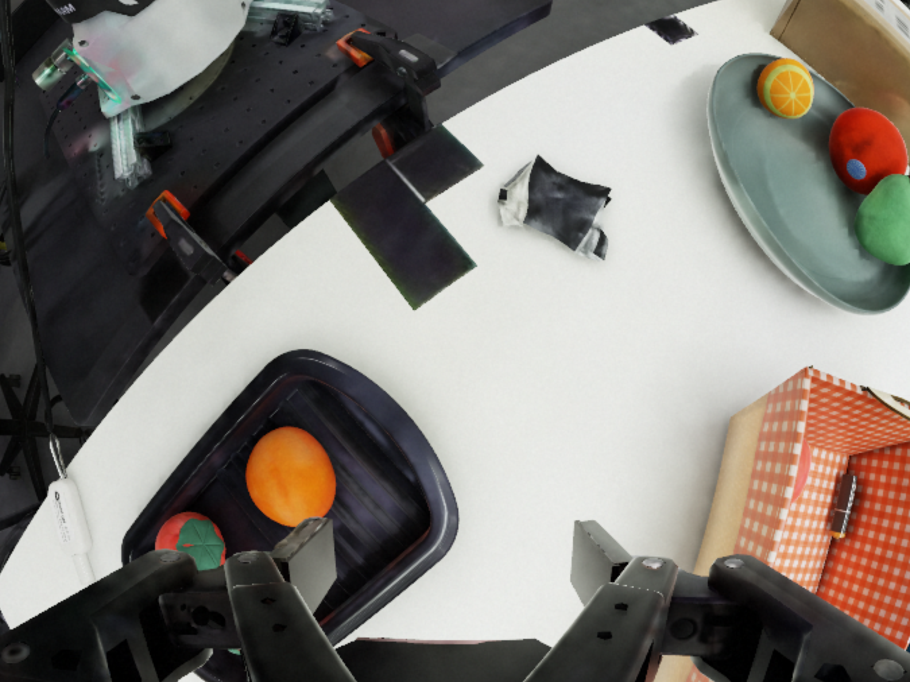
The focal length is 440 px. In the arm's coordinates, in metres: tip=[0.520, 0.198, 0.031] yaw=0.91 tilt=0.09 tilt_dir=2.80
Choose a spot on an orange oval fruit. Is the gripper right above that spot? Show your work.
Orange oval fruit: at (281, 465)
Where the gripper would land: (462, 485)
Offset right in the image ≈ -0.100 m
Offset up in the image ≈ 0.013 m
Image right, in the arm's axes = (cos(yaw), sin(yaw)) = (cos(0.91), sin(0.91)) = (0.614, 0.790)
Image up, in the arm's axes = (-sin(yaw), cos(yaw)) = (-0.790, 0.614)
Move = offset right × image right + offset up × image up = -0.100 × (0.614, 0.790) + 0.013 × (-0.790, 0.614) = (-0.072, -0.071) m
Goal = tip + move = (0.520, 0.198) + (-0.072, -0.071) = (0.448, 0.127) m
Length of the move = √((-0.072)² + (-0.071)²) = 0.101 m
Lined up (within 0.02 m)? 0.101 ≥ 0.02, so no
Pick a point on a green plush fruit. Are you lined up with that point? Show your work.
Green plush fruit: at (894, 213)
Where the gripper would land: (462, 485)
Offset right in the image ≈ 0.351 m
Offset up in the image ≈ 0.200 m
Image right, in the arm's axes = (cos(yaw), sin(yaw)) = (cos(0.91), sin(0.91)) = (0.614, 0.790)
Image up, in the arm's axes = (-sin(yaw), cos(yaw)) = (-0.790, 0.614)
Move = offset right × image right + offset up × image up = 0.351 × (0.614, 0.790) + 0.200 × (-0.790, 0.614) = (0.058, 0.400) m
Goal = tip + move = (0.520, 0.198) + (0.058, 0.400) = (0.578, 0.598) m
Length of the move = √(0.058² + 0.400²) = 0.404 m
Lined up (within 0.02 m)? 0.404 ≥ 0.02, so no
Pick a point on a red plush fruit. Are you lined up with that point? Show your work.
Red plush fruit: at (874, 136)
Where the gripper would land: (462, 485)
Offset right in the image ≈ 0.341 m
Offset up in the image ≈ 0.265 m
Image right, in the arm's axes = (cos(yaw), sin(yaw)) = (cos(0.91), sin(0.91)) = (0.614, 0.790)
Image up, in the arm's axes = (-sin(yaw), cos(yaw)) = (-0.790, 0.614)
Move = offset right × image right + offset up × image up = 0.341 × (0.614, 0.790) + 0.265 × (-0.790, 0.614) = (0.000, 0.432) m
Goal = tip + move = (0.520, 0.198) + (0.000, 0.432) = (0.520, 0.630) m
Length of the move = √(0.000² + 0.432²) = 0.432 m
Lined up (within 0.02 m)? 0.432 ≥ 0.02, so no
